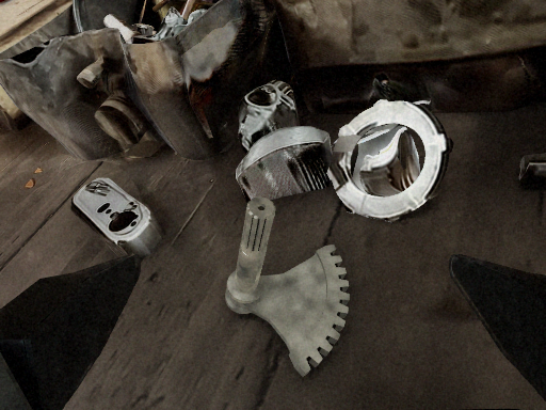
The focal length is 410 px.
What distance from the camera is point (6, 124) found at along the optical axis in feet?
2.367

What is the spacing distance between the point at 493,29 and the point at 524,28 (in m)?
0.023

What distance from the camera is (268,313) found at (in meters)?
0.295

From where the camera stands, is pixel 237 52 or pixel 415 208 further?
pixel 237 52

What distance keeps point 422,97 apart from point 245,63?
0.194m

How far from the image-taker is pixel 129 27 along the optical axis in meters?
0.575

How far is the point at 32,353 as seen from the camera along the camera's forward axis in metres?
0.074

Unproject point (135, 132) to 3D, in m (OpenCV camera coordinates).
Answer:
(-0.162, -0.085, 0.484)

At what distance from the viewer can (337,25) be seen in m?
0.397

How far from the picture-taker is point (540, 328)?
88 millimetres

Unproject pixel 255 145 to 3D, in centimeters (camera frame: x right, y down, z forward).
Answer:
(-1.7, -5.7, 39.7)

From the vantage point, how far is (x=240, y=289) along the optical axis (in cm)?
29.5

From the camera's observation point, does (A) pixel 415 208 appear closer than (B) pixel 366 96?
Yes

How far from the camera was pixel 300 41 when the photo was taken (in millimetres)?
428

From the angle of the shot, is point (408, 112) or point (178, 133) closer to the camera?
point (408, 112)

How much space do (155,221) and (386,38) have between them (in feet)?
0.934

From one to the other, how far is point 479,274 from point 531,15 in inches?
12.24
